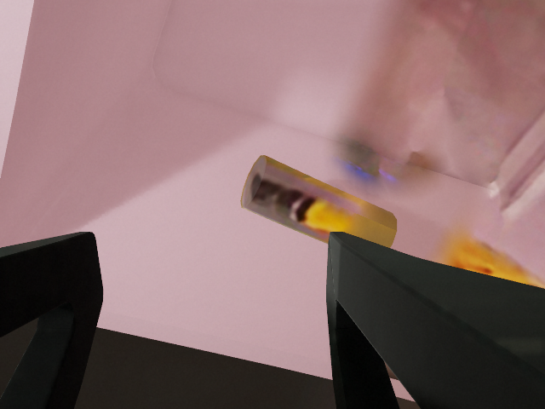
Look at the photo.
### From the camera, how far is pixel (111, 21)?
Depth: 43.6 centimetres.

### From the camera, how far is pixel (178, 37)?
Depth: 61.5 centimetres.

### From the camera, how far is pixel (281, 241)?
Depth: 56.7 centimetres.

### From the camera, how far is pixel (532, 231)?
Depth: 71.7 centimetres.

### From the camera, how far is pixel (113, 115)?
Depth: 57.1 centimetres.

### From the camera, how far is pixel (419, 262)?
Depth: 6.3 centimetres.

